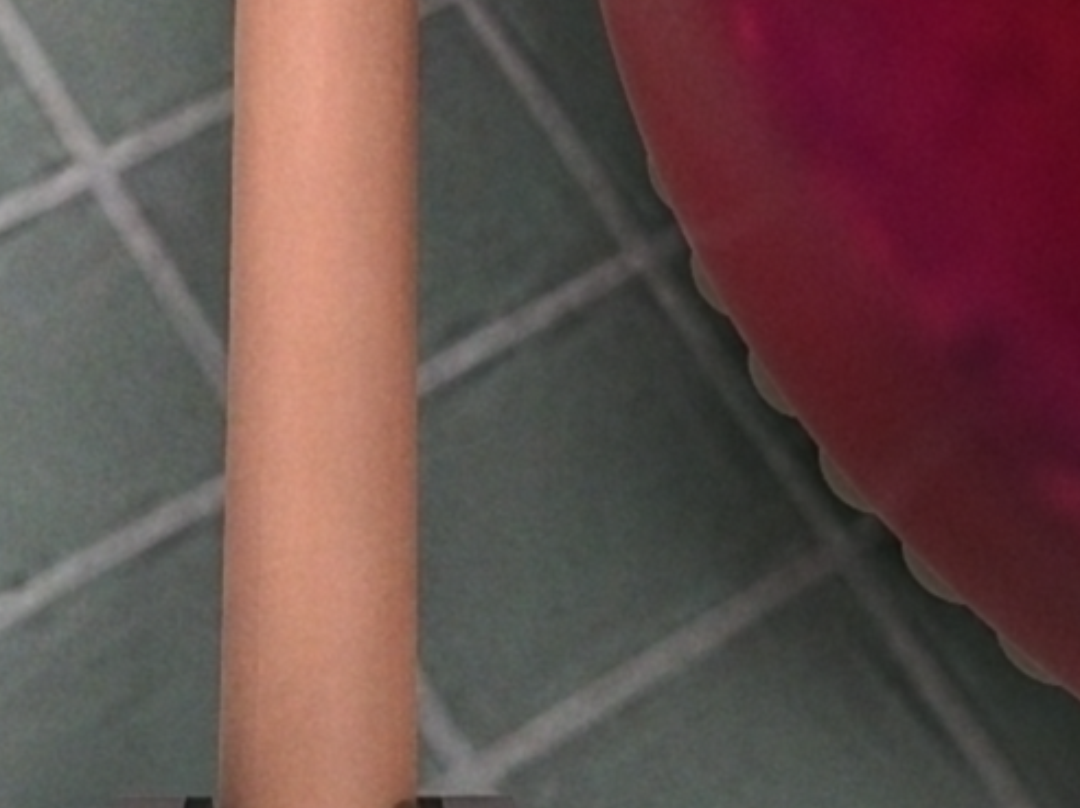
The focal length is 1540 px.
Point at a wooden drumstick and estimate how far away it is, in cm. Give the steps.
Location: (318, 406)
Opposite edges: (223, 556), (416, 556)
Apparent size = 416 - 223 = 193 px
Physical size ≈ 1.5 cm
Depth = focal length * physical size / apparent size = 1540 * 1.5 / 193 = 12.0 cm
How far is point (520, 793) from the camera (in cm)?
15.8
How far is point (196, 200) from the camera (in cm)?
17.2
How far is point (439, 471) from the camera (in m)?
0.17
